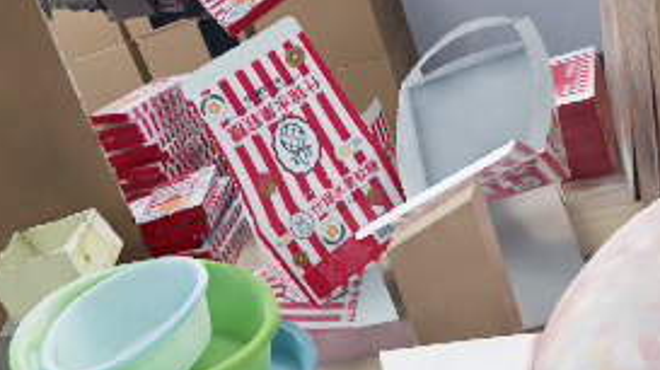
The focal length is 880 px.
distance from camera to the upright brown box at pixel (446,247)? 3.1 feet.
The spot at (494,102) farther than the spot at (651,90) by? 0.7 feet.
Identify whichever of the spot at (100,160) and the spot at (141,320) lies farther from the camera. The spot at (100,160).
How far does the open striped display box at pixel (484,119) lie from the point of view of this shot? 4.4 feet.
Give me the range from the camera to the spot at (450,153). 4.4 feet.
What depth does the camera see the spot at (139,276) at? 3.3 feet.
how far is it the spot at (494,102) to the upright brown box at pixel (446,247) 1.4 feet.
